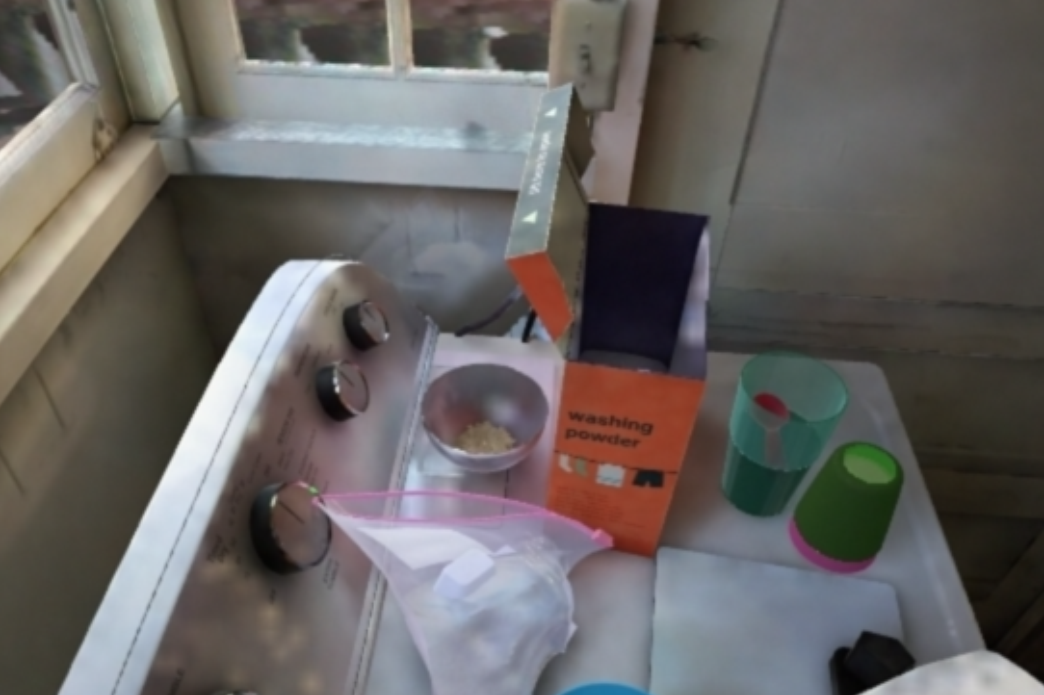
Q: Q: distance between the teal cup at (x=757, y=468) and the green cup at (x=852, y=486)?
(1) 7.8 cm
(2) 16.1 cm
(3) 3.8 cm
A: 1
Q: Q: distance between the orange detergent box at (x=600, y=480) and the steel bowl at (x=443, y=397)?
(1) 40.7 cm
(2) 20.3 cm
A: 2
Q: Q: distance between the control knob at (x=284, y=540) and the translucent bag at (x=499, y=640)?
(1) 161.7 cm
(2) 36.9 cm
(3) 77.3 cm
(4) 17.7 cm
A: 4
Q: Give me the width of the steel bowl at (x=443, y=397), please.
(1) 20.7 cm
(2) 12.0 cm
A: 2
Q: Nearer to camera: the green cup at (x=852, y=486), or the steel bowl at (x=443, y=397)?
(1) the green cup
(2) the steel bowl
A: 1
Q: How far off is the orange detergent box at (x=600, y=480) from whoever took this picture?
(1) 34.3 cm
(2) 67.2 cm
A: 2
Q: How long is the green cup at (x=852, y=486), measured along its longest visible side?
(1) 10.5 cm
(2) 5.7 cm
(3) 1.7 cm
(4) 3.1 cm
A: 1
